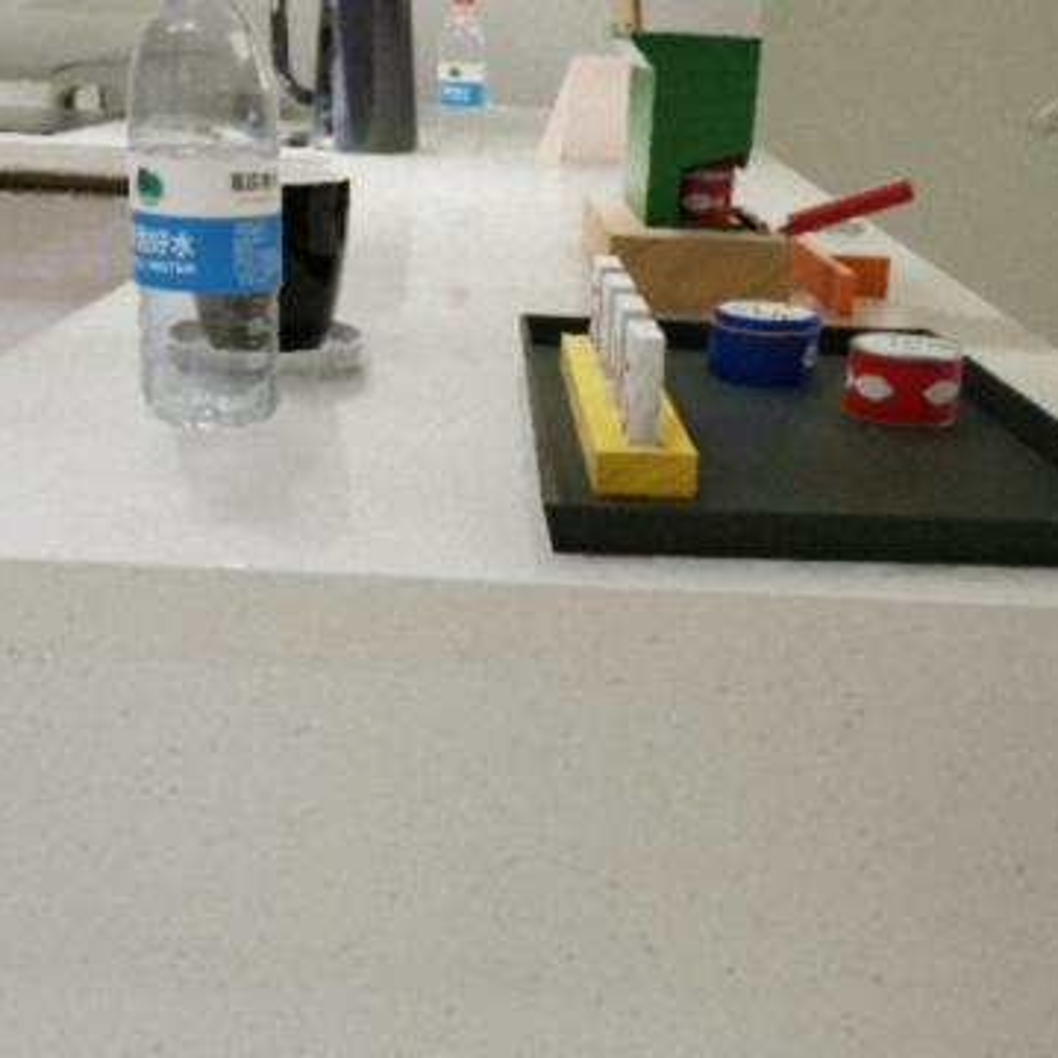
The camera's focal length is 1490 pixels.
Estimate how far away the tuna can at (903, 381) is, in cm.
70.5
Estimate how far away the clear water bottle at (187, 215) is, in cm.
62.6
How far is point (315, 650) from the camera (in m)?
0.518
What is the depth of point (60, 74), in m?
2.485
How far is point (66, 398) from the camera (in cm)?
70.8
